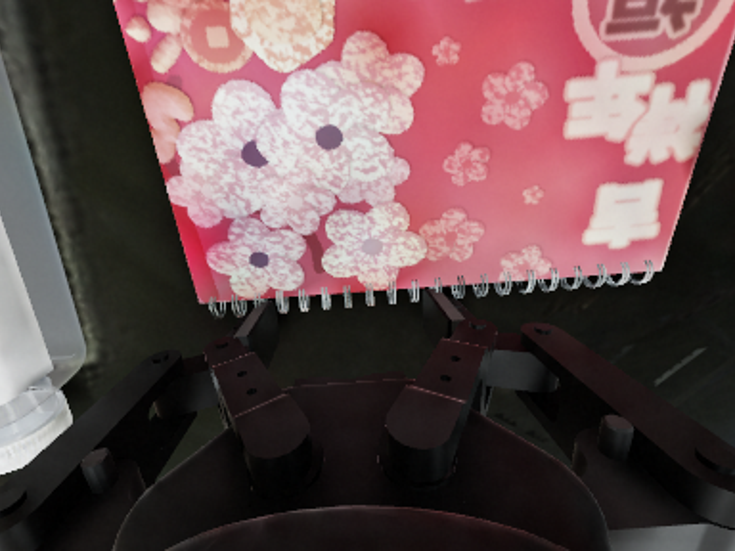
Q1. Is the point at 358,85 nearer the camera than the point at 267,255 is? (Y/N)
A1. Y.

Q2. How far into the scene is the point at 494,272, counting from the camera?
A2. Roughly 14.5 centimeters.

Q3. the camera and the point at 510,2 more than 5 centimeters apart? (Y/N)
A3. Y.

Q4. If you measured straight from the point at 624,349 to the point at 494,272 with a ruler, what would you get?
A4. Roughly 9.7 centimeters.

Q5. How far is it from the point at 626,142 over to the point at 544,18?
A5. Roughly 5.7 centimeters.

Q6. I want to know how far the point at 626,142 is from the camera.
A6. Roughly 12.8 centimeters.

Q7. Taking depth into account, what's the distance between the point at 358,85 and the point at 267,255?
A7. Roughly 7.6 centimeters.

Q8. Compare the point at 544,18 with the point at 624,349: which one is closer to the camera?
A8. The point at 544,18.

